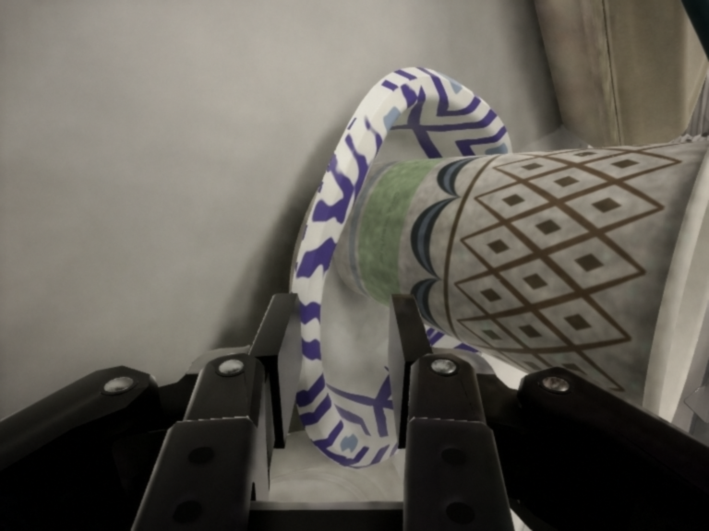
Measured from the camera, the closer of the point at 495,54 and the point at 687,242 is the point at 687,242.
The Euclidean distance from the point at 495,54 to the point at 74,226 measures 0.227m.
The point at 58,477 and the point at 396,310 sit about 0.075m from each other.
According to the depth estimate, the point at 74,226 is 0.124m from the camera.
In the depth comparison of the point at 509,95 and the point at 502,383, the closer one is the point at 502,383.
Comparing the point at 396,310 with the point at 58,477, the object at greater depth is the point at 396,310.
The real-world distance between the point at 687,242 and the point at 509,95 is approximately 0.204m.
